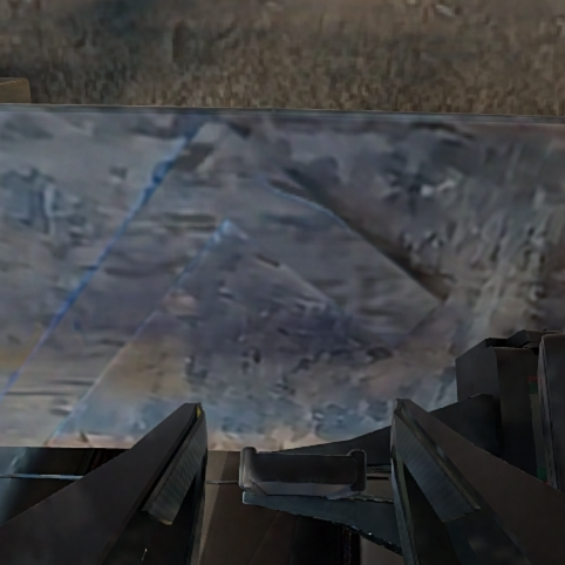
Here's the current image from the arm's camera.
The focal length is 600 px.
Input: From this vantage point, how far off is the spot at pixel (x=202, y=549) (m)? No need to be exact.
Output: It's 0.61 m away.
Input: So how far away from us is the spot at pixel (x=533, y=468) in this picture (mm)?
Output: It's roughly 176 mm from the lens.
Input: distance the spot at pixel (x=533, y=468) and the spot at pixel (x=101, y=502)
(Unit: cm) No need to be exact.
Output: Around 14 cm, point to point.
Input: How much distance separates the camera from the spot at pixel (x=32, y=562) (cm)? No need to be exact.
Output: Maybe 7 cm.
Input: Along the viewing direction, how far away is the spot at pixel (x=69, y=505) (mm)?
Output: About 87 mm from the camera.
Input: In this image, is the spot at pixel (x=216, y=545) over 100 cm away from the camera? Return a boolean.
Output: False
